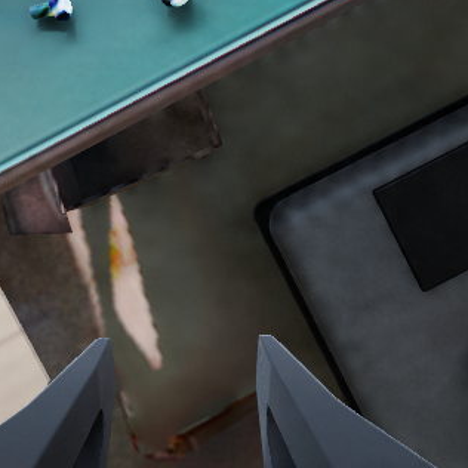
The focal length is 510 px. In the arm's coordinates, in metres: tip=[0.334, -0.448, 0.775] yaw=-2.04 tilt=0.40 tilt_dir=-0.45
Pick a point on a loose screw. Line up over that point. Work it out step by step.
Loose screw: at (62, 3)
Where the gripper would land: (192, 210)
Gap right in the picture ≈ -0.036 m
Gap up in the picture ≈ 0.094 m
Picture right, in the arm's axes = (cos(yaw), sin(yaw)) = (cos(-2.04), sin(-2.04)) = (-0.452, -0.892)
Picture up, in the arm's axes = (-sin(yaw), cos(yaw)) = (0.892, -0.452)
Move = gap right * picture right + gap up * picture up = -0.036 * (-0.452, -0.892) + 0.094 * (0.892, -0.452) = (0.100, -0.010) m
Goal = tip + move = (0.334, -0.448) + (0.100, -0.010) = (0.434, -0.458) m
Distance to move = sqrt(0.100^2 + (-0.010)^2) = 0.100 m
Already lined up (within 0.02 m)? 0.100 >= 0.02, so no
